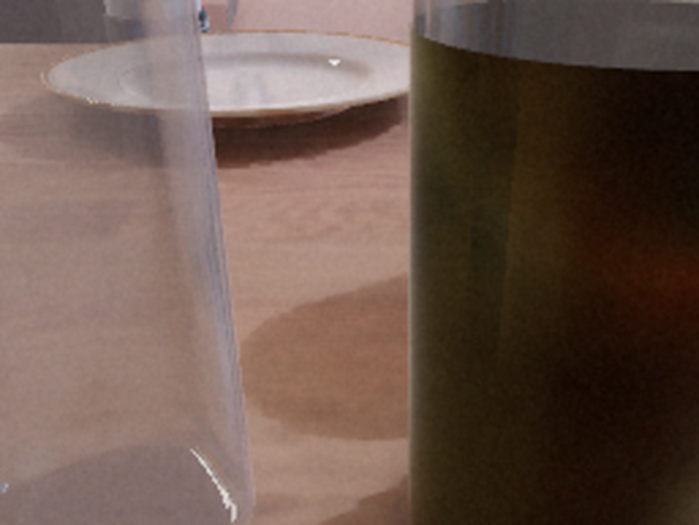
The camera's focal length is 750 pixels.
What's the straight distance from the jar located at (673, 50) over to the clear container located at (1, 238) (centimetres)? Reply in plain English.
About 9.3 centimetres apart.

What's the straight distance from the point at (308, 170) over to the point at (523, 463) (centimetres)? Reply in plain English.
About 29.4 centimetres apart.

What's the straight distance from the point at (240, 150) over to the point at (229, 129) (centimetres)? Reply in plain English.
About 4.6 centimetres apart.

What's the straight distance from the point at (311, 53) over to the point at (273, 205) (centimetres)? Reply in plain English.
About 27.9 centimetres apart.

The jar located at (673, 50) is how far from the camera (centimetres)? Reply in plain English.
The camera is 9.1 centimetres from the jar located at (673, 50).

Guess how far the point at (523, 463) is from the lens. Use centimetres. Reply in plain English.
Approximately 12.3 centimetres.

